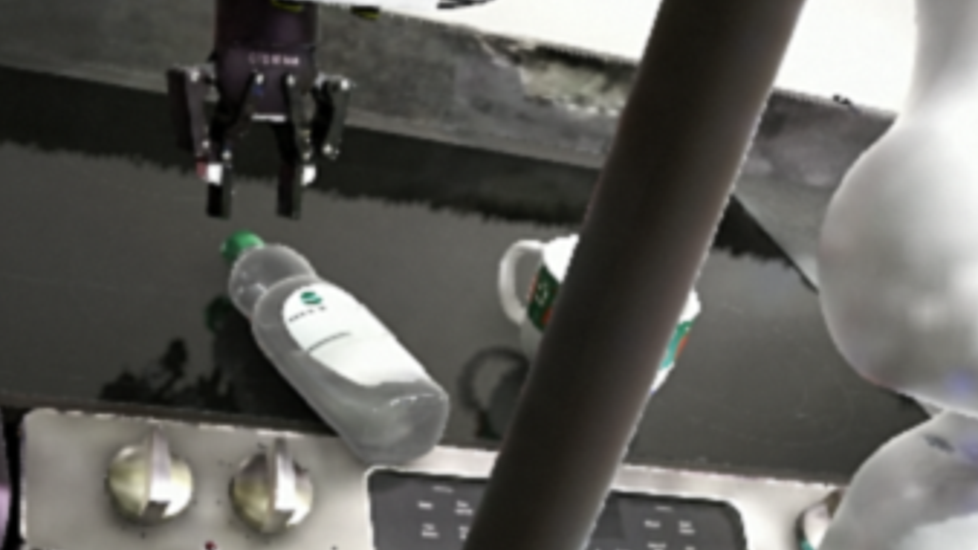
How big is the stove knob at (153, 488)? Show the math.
Real span ≈ 5.2 cm
Endpoints: (124, 448), (175, 517)
Apparent span = √((175 − 124)² + (517 − 448)²) = 86 px
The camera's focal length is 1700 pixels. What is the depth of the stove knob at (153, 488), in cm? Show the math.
Distance from the camera = focal length × real span ÷ apparent span = 1700 × 5.2 ÷ 86 = 102.8 cm
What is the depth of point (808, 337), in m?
1.492
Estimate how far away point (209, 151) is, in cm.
118.0
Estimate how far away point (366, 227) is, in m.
1.402
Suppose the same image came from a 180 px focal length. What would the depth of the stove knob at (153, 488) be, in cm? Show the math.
Distance from the camera = focal length × real span ÷ apparent span = 180 × 5.2 ÷ 86 = 10.9 cm
